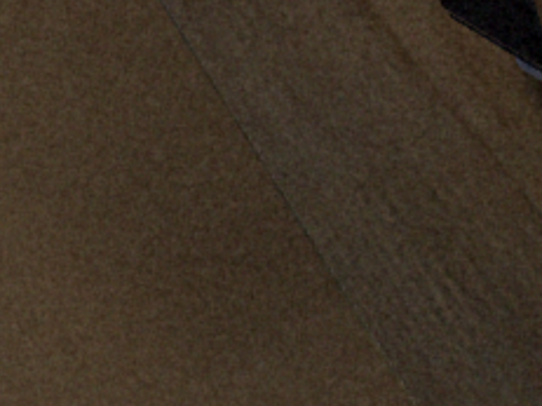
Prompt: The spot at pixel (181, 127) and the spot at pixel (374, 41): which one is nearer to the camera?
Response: The spot at pixel (181, 127)

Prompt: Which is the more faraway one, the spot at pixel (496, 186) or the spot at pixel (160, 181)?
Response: The spot at pixel (496, 186)

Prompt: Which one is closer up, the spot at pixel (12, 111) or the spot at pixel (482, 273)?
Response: The spot at pixel (12, 111)

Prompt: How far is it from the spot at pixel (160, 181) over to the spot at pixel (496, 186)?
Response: 225 mm

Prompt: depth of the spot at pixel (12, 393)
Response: 1046 mm

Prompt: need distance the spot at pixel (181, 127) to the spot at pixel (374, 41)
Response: 252 mm

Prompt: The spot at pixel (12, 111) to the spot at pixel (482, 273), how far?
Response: 196 mm

